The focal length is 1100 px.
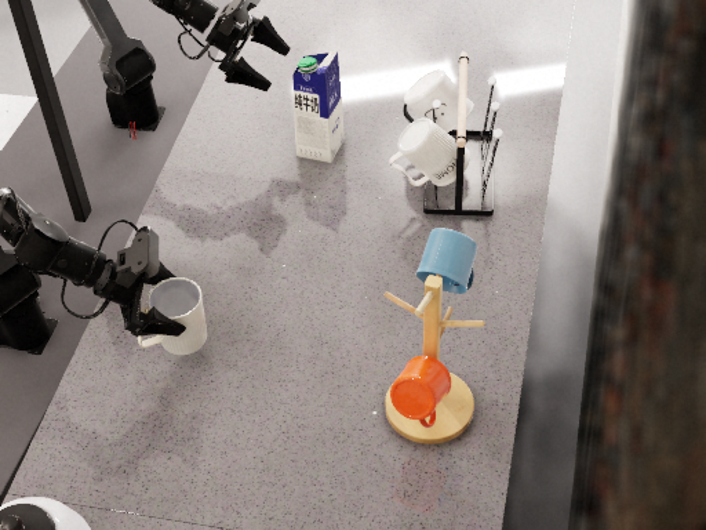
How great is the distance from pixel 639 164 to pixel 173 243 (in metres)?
0.80

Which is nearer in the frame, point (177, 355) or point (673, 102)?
point (673, 102)

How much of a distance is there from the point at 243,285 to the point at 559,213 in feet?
4.95

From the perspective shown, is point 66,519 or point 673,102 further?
point 66,519

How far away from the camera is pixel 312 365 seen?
5.670 ft

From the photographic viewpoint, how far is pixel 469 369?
1710mm

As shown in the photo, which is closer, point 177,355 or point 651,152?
point 651,152

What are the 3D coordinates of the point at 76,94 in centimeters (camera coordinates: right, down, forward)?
(-59.3, -36.5, 235.8)

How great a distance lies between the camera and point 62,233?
1.55 metres

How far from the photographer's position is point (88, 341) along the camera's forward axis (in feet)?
5.84

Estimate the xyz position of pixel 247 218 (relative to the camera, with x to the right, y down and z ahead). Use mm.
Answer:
(-189, -83, 1965)

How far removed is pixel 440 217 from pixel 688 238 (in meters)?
1.06

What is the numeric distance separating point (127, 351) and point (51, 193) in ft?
1.70

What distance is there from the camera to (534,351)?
109.89 inches

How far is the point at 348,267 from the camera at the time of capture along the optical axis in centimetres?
187.2

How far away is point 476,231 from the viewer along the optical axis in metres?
1.92

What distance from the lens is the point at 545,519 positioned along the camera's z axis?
8.062 ft
